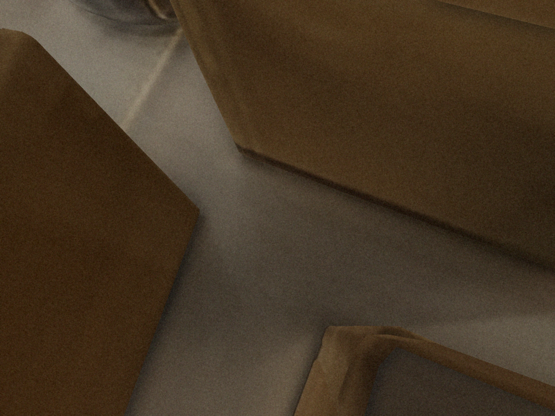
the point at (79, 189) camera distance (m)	0.066
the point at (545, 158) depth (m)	0.067
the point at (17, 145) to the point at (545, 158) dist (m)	0.092
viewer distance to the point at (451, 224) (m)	0.113
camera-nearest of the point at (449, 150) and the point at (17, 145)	point at (17, 145)
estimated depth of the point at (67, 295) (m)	0.070
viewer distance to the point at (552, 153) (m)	0.065
